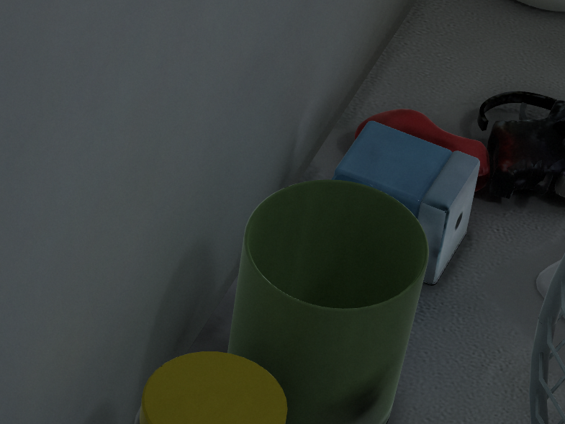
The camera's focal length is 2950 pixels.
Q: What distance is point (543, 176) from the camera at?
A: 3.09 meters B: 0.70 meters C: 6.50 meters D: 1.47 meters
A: D: 1.47 meters
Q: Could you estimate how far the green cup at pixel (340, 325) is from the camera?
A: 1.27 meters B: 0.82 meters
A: A: 1.27 meters
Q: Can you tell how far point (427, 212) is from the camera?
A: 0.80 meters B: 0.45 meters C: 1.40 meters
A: C: 1.40 meters
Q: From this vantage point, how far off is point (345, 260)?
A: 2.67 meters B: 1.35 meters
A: B: 1.35 meters
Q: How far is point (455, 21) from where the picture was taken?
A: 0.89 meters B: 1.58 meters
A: B: 1.58 meters
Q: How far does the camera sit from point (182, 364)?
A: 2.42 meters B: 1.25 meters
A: B: 1.25 meters
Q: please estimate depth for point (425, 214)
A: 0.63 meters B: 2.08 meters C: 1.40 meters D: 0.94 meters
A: C: 1.40 meters
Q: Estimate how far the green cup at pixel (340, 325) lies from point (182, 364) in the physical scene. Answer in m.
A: 0.07 meters
